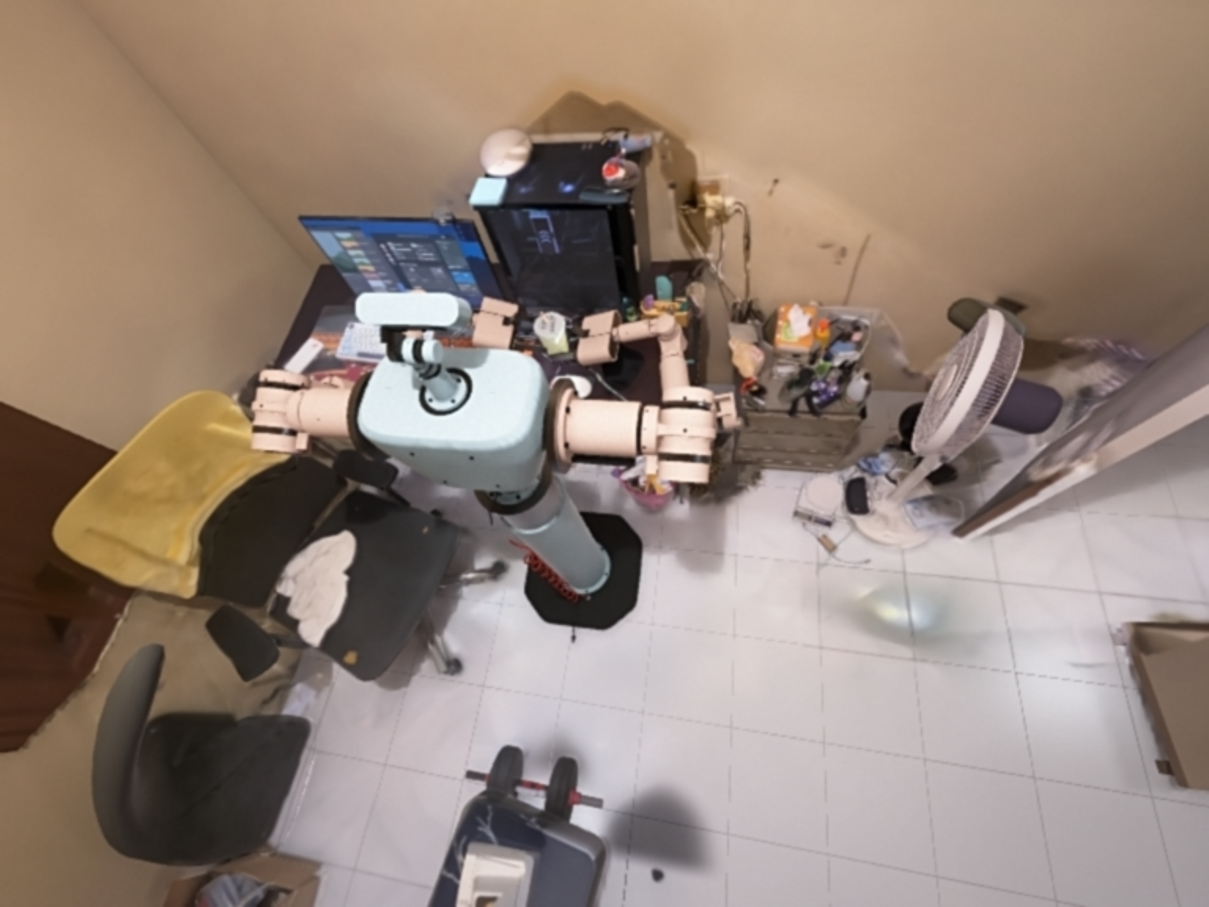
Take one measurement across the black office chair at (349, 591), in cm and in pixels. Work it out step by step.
Actual span ≈ 67.0 cm
Edges: (349, 449), (349, 673)
Span in pixels = 673 - 449 = 224 px
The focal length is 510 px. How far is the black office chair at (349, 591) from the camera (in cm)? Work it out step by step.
Distance = focal length * actual span / span in pixels = 510 * 67.0 / 224 = 152.5 cm
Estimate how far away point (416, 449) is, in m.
0.82
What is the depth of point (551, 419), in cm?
80.3
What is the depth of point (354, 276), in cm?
162.9
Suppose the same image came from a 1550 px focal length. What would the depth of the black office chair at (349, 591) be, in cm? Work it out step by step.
Distance = focal length * actual span / span in pixels = 1550 * 67.0 / 224 = 463.6 cm
